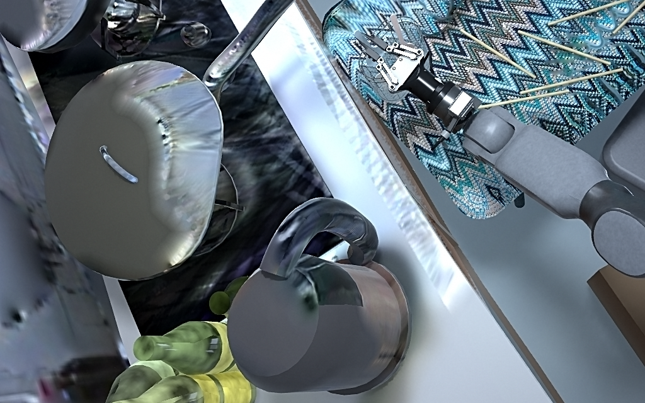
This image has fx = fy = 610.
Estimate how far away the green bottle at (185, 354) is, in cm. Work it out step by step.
Physical span ≈ 6.7 cm
Endpoints: (183, 323), (187, 374)
Span in pixels = √((187 − 183)² + (374 − 323)²) = 51 px
Depth = focal length × physical span ÷ span in pixels = 610 × 6.7 ÷ 51 = 80.1 cm
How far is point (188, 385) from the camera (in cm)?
80.3
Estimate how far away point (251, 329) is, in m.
0.681
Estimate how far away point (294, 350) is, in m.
0.664
